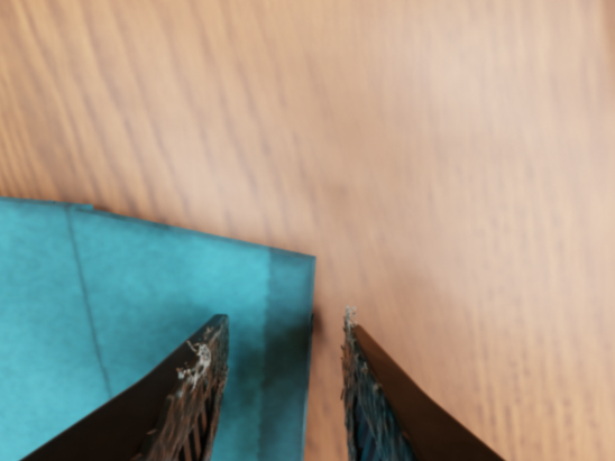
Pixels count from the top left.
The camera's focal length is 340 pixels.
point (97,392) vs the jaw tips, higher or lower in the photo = Lower
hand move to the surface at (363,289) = 24 mm to the right, then 3 mm up, then 18 mm forward
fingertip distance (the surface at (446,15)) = 103 mm
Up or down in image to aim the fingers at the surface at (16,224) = Up
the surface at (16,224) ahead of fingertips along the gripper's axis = 16 mm
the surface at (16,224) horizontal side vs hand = Left
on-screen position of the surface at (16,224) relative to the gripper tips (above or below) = Above
